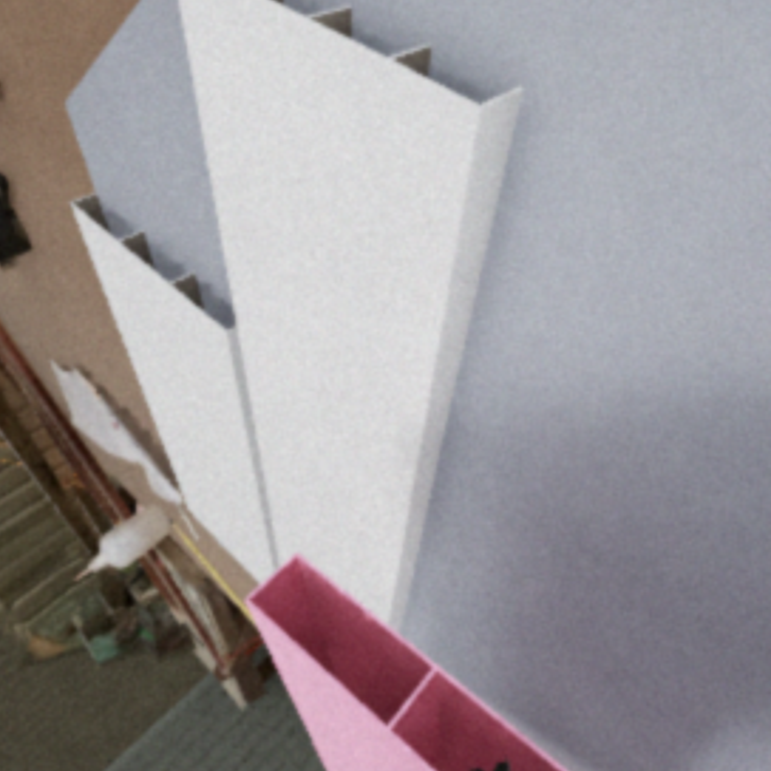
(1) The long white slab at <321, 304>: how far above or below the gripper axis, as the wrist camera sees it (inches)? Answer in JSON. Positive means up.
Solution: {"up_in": 2.3}
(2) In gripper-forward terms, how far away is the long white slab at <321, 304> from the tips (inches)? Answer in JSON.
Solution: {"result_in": 4.8}
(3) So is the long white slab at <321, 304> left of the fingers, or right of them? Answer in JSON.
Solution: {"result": "left"}
